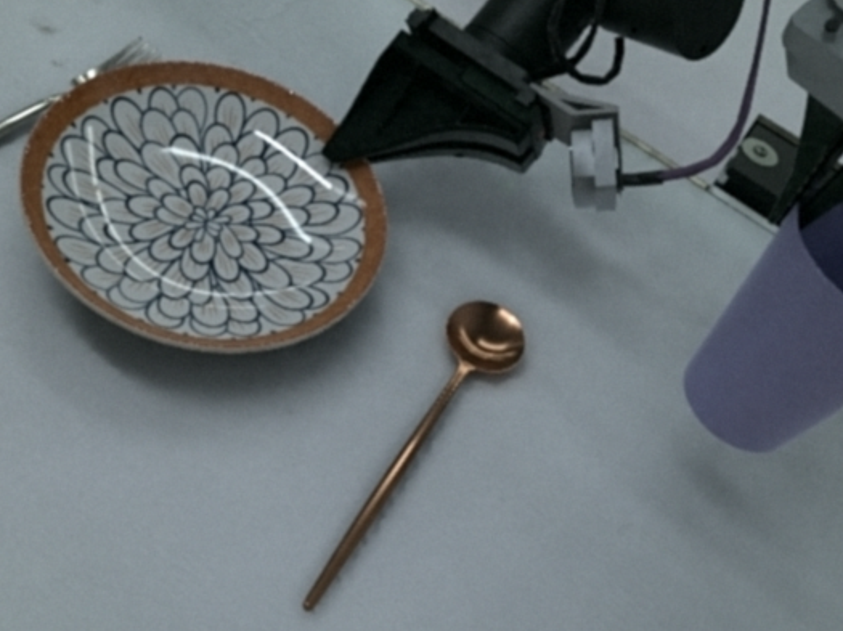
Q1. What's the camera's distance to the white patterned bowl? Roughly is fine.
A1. 21 in

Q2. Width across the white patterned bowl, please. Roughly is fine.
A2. 8 in

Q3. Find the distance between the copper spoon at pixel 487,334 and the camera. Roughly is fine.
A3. 21 in

